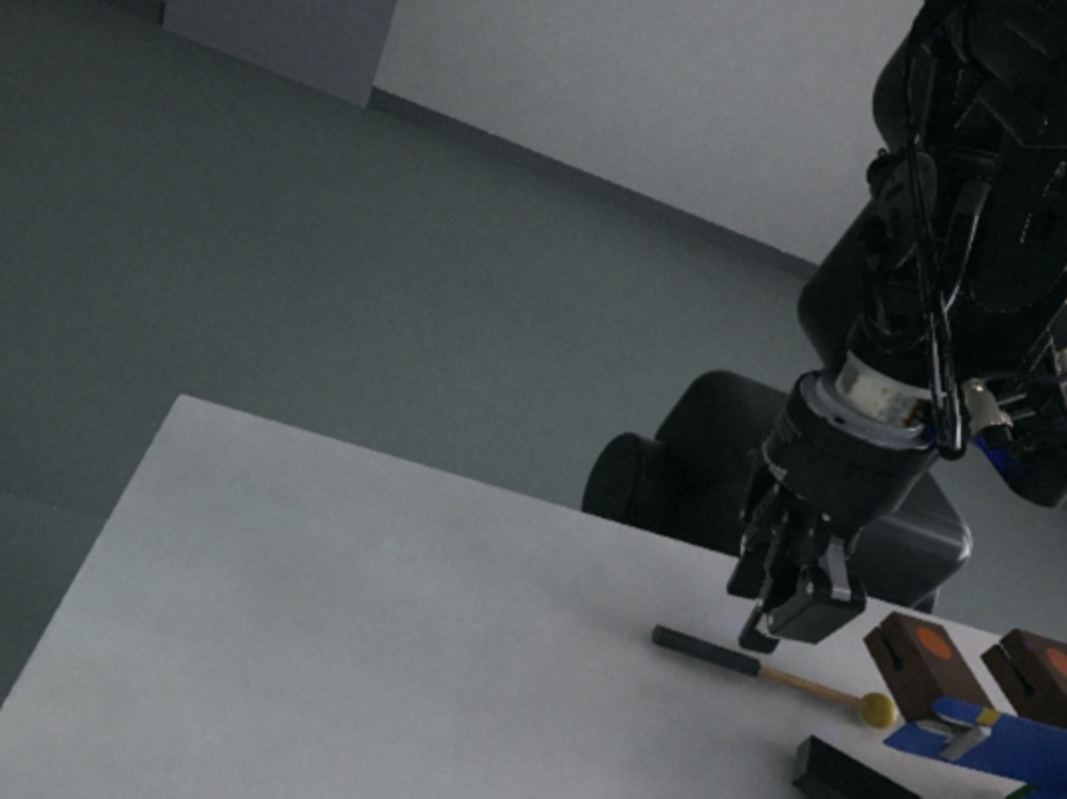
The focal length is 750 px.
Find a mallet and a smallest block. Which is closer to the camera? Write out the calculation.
Mallet: pixel (883, 713), depth ≈ 51.2 cm
Smallest block: pixel (915, 673), depth ≈ 39.2 cm
Depths: 39.2 < 51.2
Closer to the camera: smallest block
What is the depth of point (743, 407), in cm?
68.4
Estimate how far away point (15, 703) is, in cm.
33.5
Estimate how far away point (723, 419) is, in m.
0.68
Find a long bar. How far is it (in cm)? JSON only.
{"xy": [1003, 753], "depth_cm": 38.5}
